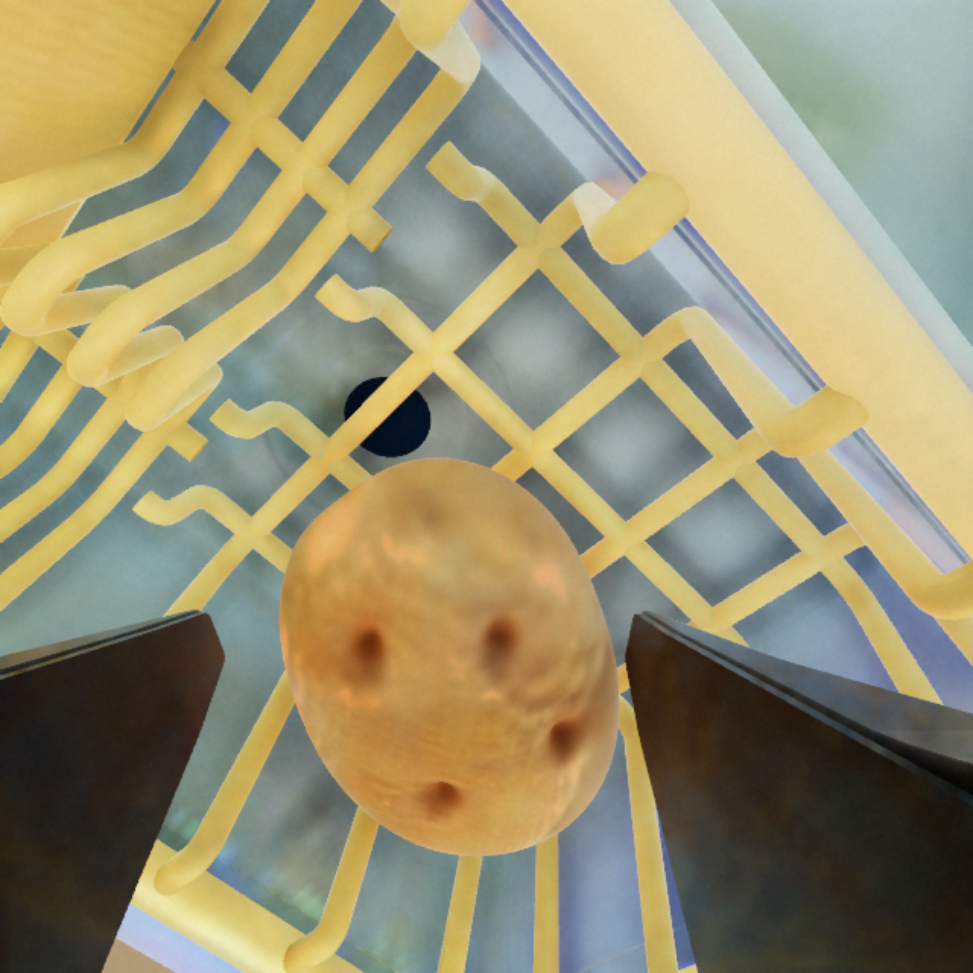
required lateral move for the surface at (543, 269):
Right
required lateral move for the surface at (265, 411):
Left
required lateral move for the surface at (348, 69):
Left
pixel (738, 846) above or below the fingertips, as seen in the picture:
Below
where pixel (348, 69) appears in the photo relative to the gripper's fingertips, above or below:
Above
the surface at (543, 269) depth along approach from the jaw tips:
34 mm
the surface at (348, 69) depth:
105 mm
